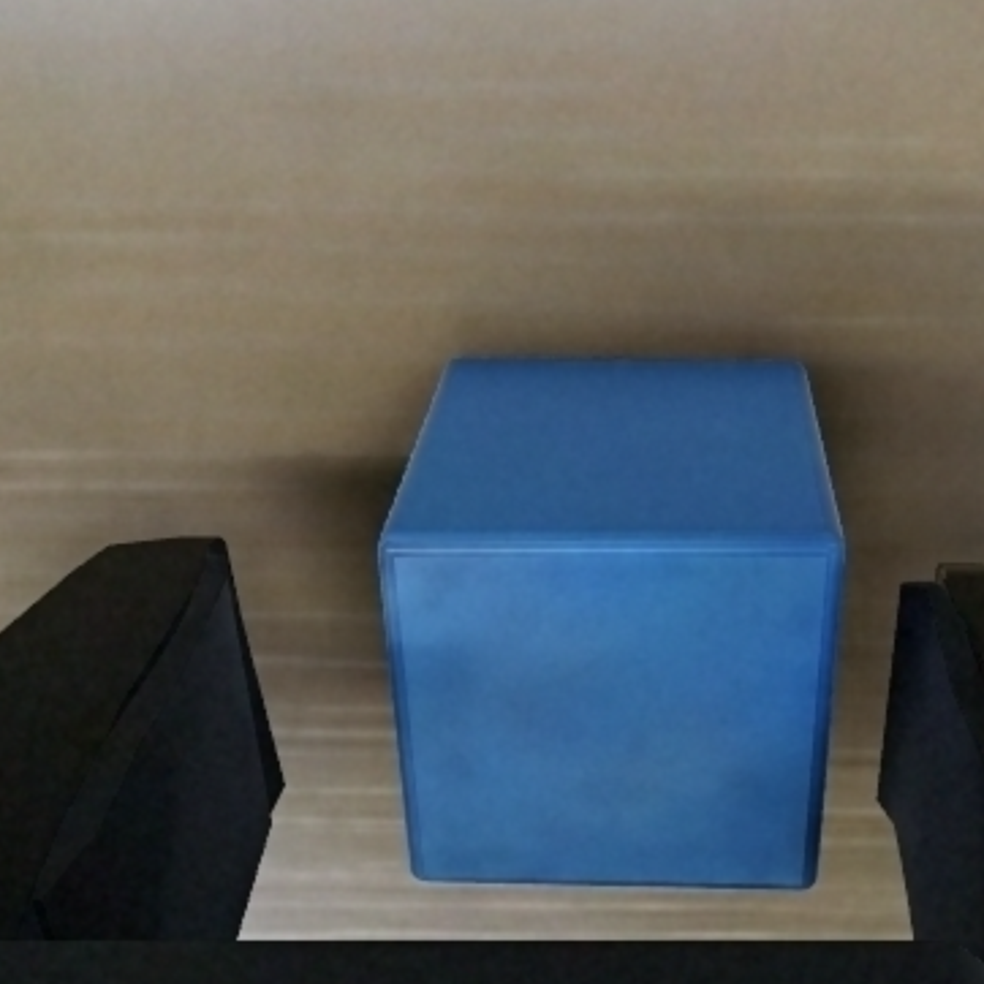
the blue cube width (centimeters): 3
